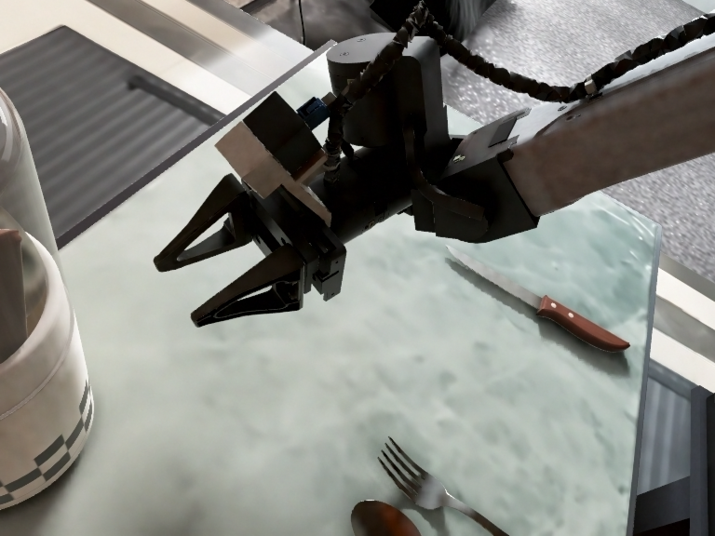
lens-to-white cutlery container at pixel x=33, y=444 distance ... 27.0 cm
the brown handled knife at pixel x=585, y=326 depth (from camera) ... 53.5 cm
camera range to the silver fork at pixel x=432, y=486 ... 39.7 cm
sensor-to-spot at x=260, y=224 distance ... 38.8 cm
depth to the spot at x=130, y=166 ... 90.6 cm
